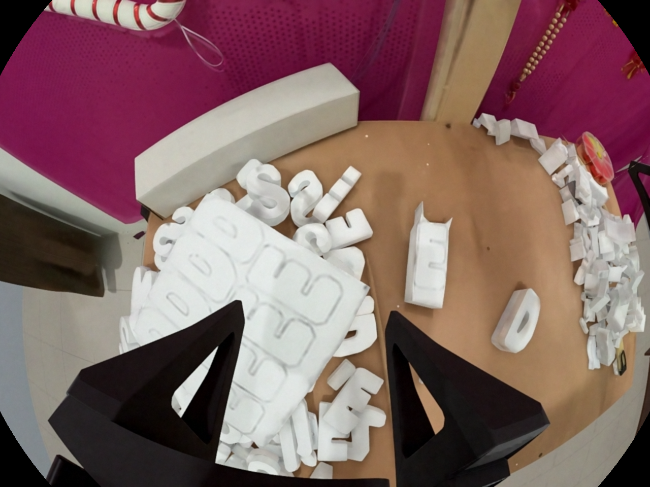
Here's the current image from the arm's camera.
**Are the gripper and the white block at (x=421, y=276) aligned to within 2 in? True or false?**
false

**Give the vertical distance between the gripper's pointing direction and the long white cardboard box at (x=185, y=151) in the hand-mounted camera view.**
2.5 in up

**What is the remaining forward travel for the fingers to reach the white block?**
around 3.9 in

**Side offset from my fingertips to the long white cardboard box at (x=185, y=151)?**
5.8 in to the left

**State the up/down offset of the point at (x=184, y=157) from the gripper's pointing line in the end effector's frame.**
2.3 in up

